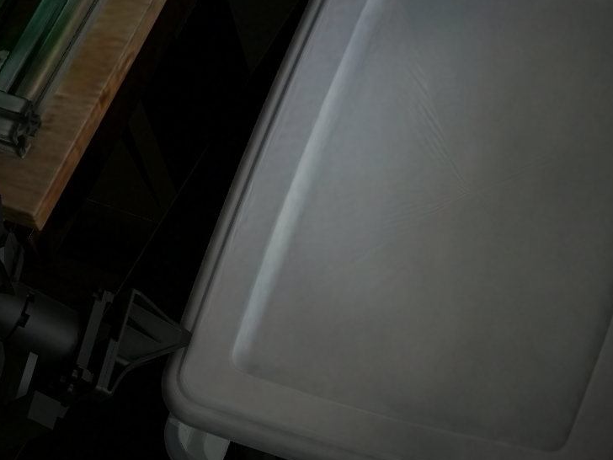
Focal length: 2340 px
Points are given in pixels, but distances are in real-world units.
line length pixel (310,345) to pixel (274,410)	7 centimetres
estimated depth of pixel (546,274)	205 centimetres
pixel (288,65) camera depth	217 centimetres
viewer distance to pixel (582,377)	199 centimetres
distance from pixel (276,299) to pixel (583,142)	31 centimetres
